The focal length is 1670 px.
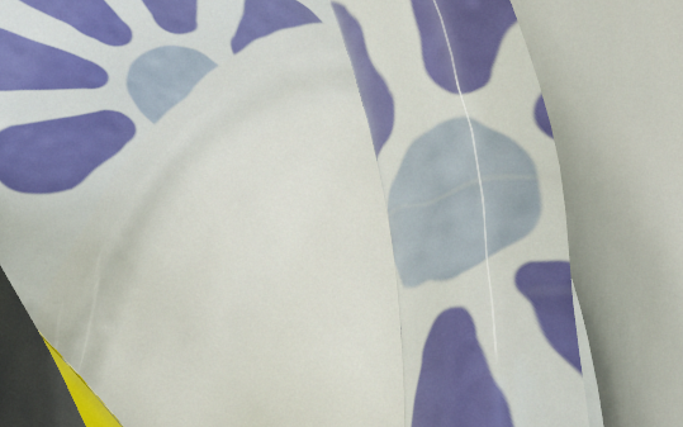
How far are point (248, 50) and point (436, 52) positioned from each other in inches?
3.14

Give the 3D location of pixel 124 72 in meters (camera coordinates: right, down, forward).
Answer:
(-0.024, -0.015, 0.184)

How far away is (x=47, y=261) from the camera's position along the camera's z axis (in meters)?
0.20

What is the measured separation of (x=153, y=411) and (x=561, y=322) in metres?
0.11

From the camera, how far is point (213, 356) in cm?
17.9

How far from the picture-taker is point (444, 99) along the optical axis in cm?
9.5

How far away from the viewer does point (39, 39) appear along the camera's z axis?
184mm

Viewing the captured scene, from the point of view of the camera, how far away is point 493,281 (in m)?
0.09

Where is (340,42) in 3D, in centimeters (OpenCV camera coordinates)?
(0.0, -1.7, 16.3)

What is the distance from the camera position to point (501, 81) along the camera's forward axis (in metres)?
0.10

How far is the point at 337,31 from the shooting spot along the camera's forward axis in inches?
6.34

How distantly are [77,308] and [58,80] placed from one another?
3.0 centimetres

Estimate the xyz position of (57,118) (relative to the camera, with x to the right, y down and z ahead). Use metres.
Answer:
(-0.032, -0.011, 0.191)

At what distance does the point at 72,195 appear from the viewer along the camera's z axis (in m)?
0.20

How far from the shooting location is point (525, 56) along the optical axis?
9.6 cm
